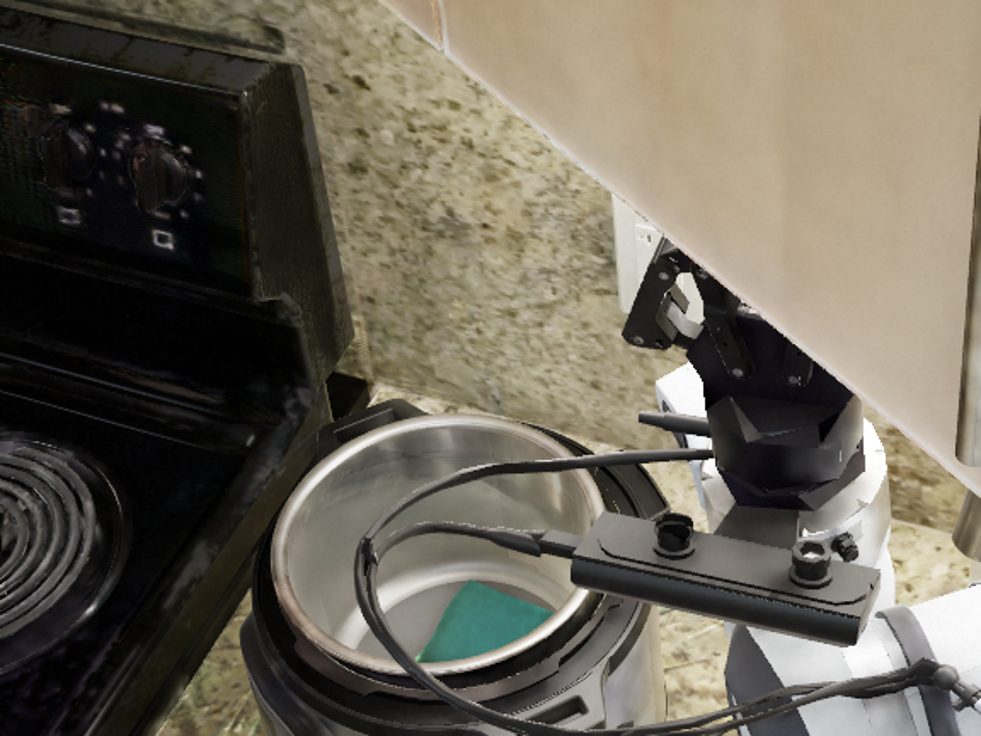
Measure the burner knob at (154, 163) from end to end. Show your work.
Actual size ≈ 4.3 cm
Endpoints: (149, 141), (165, 202)
Size in pixels = sqrt((165 - 149)^2 + (202 - 141)^2) = 63 px
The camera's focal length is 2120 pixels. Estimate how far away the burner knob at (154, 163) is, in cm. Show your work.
Depth = focal length * actual size / size in pixels = 2120 * 4.3 / 63 = 144.7 cm
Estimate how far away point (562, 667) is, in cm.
120.9
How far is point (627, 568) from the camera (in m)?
0.933
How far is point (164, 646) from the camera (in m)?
1.408
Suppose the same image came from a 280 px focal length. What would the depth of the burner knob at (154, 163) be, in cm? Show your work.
Depth = focal length * actual size / size in pixels = 280 * 4.3 / 63 = 19.1 cm
